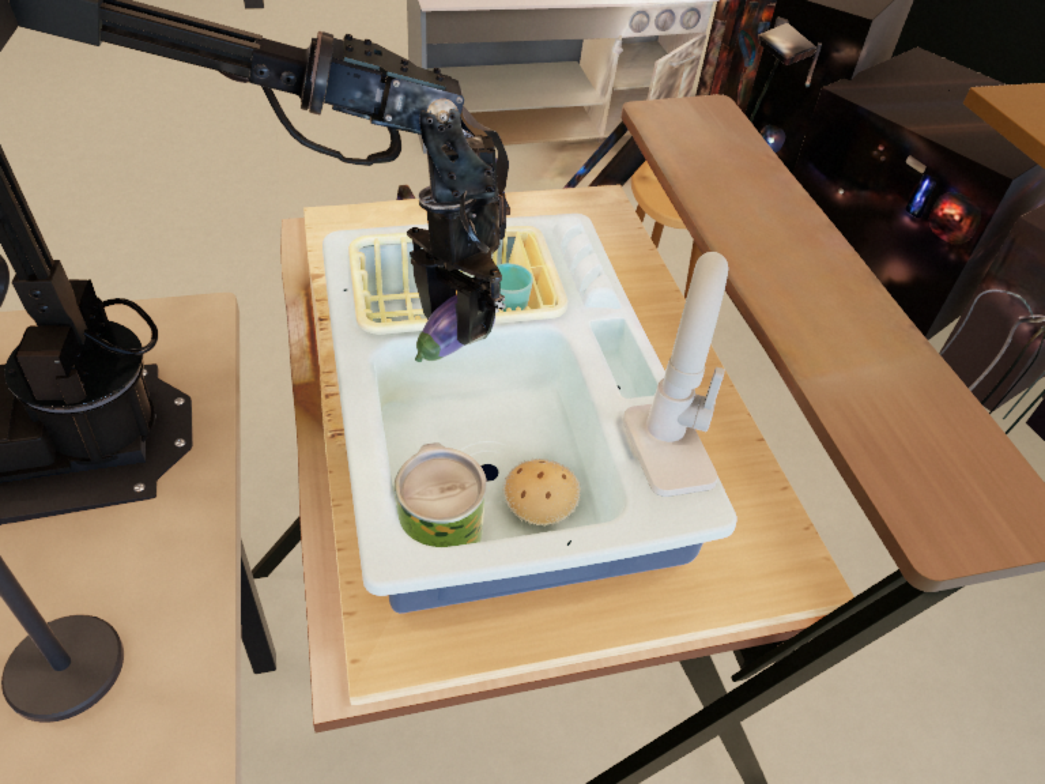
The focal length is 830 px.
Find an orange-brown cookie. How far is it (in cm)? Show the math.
Position in the image: (535, 482)
Endpoints: (503, 492), (579, 492)
Span in the image = 579 − 503 = 76 px
Real span ≈ 5.8 cm
Distance from the camera = focal length × real span / span in the image = 830 × 5.8 / 76 = 63.3 cm
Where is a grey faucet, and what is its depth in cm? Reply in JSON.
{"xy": [671, 404], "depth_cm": 59.8}
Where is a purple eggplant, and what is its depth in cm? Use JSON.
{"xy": [445, 324], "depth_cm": 62.2}
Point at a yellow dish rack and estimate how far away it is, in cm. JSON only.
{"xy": [395, 327], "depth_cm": 69.0}
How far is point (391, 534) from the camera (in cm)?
55.8
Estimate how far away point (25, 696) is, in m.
0.558
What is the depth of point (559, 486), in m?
0.632
